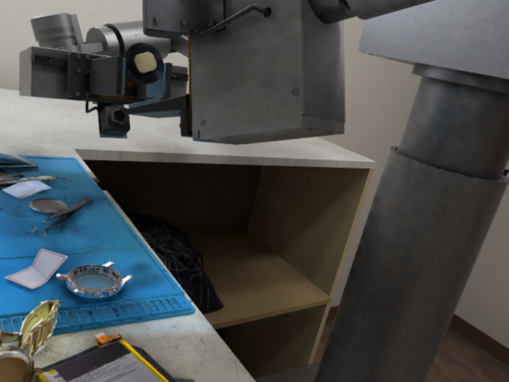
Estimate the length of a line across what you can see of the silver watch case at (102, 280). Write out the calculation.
Actual size ~ 5.2 cm
Endpoints: (66, 285), (132, 276)
Size in pixels = sqrt((132 - 66)**2 + (285 - 276)**2) = 67 px
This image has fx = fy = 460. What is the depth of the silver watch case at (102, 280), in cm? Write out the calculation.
Distance from the camera = focal length * actual size / size in pixels = 460 * 5.2 / 67 = 35.7 cm
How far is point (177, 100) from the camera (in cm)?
31.0
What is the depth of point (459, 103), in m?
0.566
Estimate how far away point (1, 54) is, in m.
1.070
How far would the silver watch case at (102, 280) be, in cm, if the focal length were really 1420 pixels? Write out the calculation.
Distance from the camera = focal length * actual size / size in pixels = 1420 * 5.2 / 67 = 110.2 cm
